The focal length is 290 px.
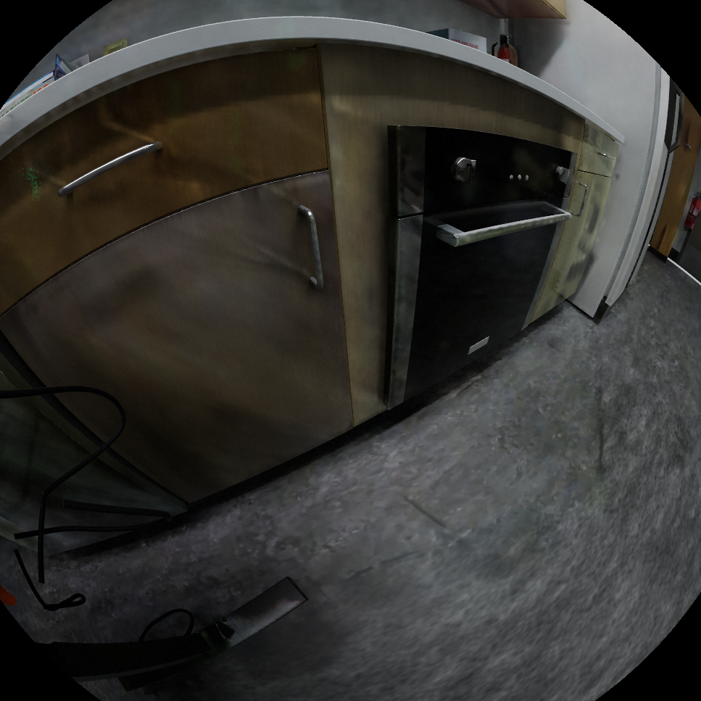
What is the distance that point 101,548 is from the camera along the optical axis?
51.5cm

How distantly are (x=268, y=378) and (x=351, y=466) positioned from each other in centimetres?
41.8

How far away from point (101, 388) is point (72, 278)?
0.542ft

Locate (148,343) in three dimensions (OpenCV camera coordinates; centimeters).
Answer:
(-25.6, -0.9, 31.0)

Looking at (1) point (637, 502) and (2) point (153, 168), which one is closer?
(2) point (153, 168)

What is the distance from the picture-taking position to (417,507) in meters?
0.654

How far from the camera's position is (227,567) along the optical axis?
0.546 metres

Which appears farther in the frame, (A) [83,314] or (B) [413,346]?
(B) [413,346]

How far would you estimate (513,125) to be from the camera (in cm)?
36.4

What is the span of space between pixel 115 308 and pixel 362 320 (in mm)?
371

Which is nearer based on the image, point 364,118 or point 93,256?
point 93,256

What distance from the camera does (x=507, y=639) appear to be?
0.370 m

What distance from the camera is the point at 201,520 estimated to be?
63.2 centimetres

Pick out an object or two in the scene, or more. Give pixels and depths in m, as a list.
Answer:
- cupboard door (578, 232): 0.751 m
- oven door (453, 271): 0.492 m
- cabinet drawer (115, 172): 0.179 m

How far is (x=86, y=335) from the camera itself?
25.2cm

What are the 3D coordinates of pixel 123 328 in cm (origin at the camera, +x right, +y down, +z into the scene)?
(-27.3, -2.7, 27.9)

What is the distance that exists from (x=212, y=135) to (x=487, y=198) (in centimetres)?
42.6

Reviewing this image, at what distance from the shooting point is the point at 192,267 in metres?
0.289
